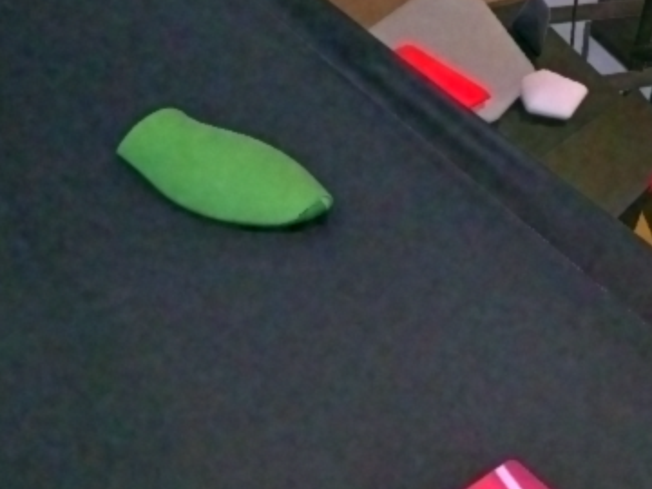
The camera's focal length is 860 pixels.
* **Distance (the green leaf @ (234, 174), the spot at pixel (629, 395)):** 10.4 cm
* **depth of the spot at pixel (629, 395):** 16.9 cm
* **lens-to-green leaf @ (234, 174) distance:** 20.9 cm
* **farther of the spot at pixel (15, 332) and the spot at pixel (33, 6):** the spot at pixel (33, 6)
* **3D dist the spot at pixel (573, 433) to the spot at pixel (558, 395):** 1.0 cm
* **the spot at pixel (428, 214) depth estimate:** 21.7 cm
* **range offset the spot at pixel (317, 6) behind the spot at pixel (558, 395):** 15.2 cm
